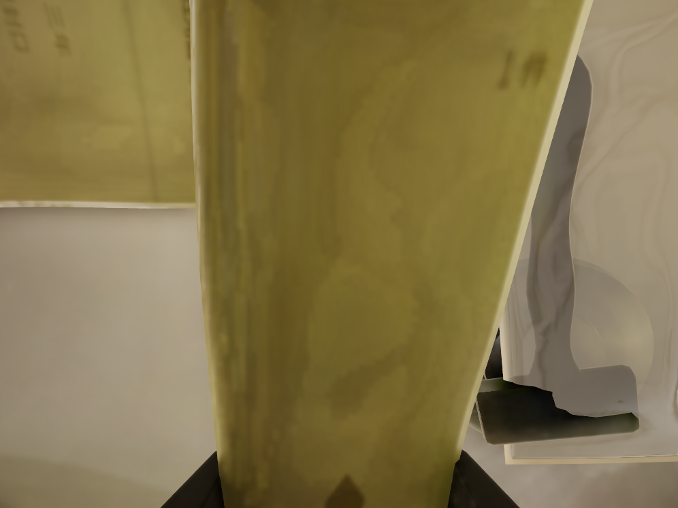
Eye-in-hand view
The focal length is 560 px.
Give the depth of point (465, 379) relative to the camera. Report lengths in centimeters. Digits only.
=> 8.2
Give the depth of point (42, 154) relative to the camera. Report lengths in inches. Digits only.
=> 4.8
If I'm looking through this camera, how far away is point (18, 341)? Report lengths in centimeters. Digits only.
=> 14.9
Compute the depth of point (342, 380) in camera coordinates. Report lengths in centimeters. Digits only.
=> 7.7
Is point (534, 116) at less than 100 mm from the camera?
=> Yes.
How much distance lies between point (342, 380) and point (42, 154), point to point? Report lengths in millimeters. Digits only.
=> 86
